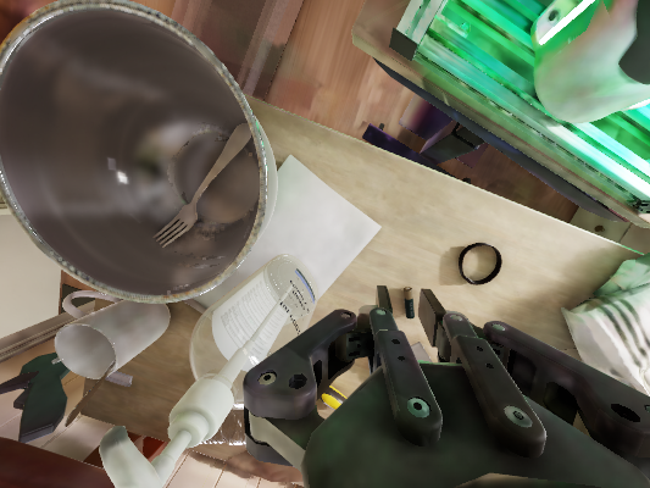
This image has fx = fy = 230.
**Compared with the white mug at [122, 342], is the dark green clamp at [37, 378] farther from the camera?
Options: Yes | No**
Yes

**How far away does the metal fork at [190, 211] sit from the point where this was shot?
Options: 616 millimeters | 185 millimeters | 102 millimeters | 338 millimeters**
338 millimeters

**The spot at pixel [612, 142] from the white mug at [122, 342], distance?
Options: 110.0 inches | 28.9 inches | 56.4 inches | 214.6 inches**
28.9 inches

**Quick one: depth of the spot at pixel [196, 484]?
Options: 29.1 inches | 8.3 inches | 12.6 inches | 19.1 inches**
19.1 inches

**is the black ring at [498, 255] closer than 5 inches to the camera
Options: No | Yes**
No

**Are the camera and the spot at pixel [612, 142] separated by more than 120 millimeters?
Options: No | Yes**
Yes

